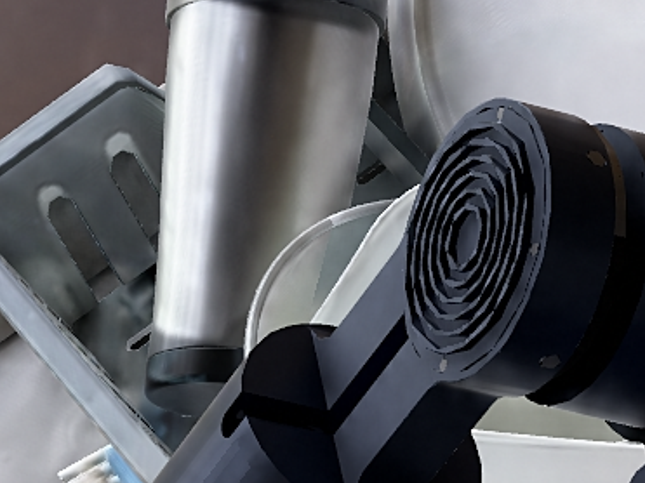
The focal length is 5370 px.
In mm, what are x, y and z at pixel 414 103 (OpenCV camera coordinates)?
(34, -50, 1957)

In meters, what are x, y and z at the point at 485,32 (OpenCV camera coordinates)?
(0.058, -0.074, 1.895)

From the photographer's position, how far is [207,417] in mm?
1416

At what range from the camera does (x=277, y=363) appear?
1413 millimetres

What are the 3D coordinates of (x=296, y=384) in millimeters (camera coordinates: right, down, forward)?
(-7, 38, 1411)

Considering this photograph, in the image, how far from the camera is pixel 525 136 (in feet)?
4.425

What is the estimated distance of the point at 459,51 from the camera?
190.8 cm

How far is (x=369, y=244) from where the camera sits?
178.9 centimetres

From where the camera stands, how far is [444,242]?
1.371m

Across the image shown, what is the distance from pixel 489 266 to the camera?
134.7 centimetres

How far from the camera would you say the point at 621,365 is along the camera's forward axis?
4.432 feet

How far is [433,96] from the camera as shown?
1918 mm
